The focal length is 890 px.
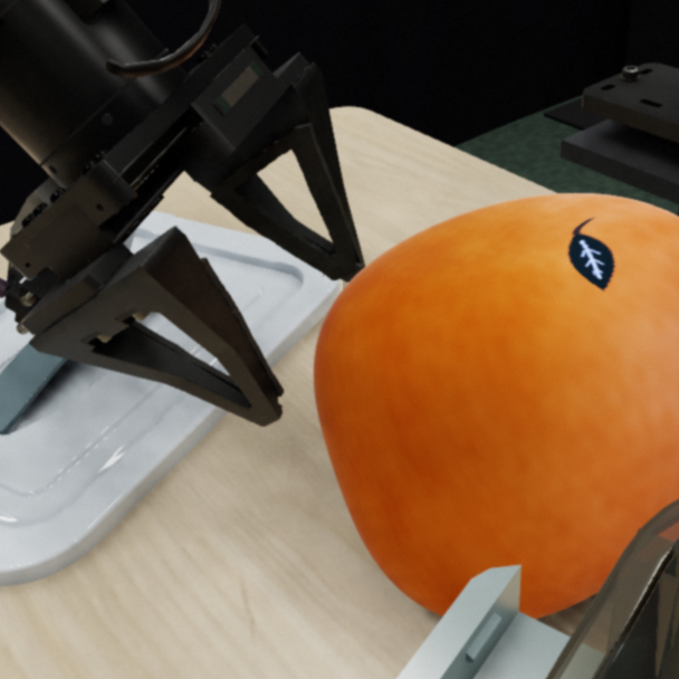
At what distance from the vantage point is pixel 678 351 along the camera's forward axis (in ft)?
0.752

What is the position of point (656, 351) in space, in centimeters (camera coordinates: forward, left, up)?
(22.8, -8.2, -0.3)

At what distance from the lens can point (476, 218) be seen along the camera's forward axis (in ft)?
0.919

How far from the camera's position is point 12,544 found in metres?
0.322

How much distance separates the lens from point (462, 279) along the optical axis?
0.245m

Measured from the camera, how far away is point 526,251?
0.250m

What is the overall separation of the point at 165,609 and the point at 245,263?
0.221 m

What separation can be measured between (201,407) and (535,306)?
0.603 ft

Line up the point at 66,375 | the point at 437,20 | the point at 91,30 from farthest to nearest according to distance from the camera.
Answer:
the point at 437,20 → the point at 66,375 → the point at 91,30

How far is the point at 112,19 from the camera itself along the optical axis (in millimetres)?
278

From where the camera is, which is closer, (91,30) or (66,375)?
(91,30)

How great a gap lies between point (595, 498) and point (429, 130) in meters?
1.730

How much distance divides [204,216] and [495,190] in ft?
0.565

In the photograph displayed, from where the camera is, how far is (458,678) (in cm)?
15.2

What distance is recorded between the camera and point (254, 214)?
0.362 m

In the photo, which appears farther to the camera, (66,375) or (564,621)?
(66,375)

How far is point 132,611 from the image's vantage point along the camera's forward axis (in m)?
0.304

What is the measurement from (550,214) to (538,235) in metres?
0.012

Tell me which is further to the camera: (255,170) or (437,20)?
(437,20)

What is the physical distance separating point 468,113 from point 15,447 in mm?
1711

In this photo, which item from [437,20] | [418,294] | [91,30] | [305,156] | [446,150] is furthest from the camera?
[437,20]

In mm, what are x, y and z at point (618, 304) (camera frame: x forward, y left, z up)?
(232, -73, 9)

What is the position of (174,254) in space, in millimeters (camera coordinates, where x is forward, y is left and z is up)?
(257, 47, 24)
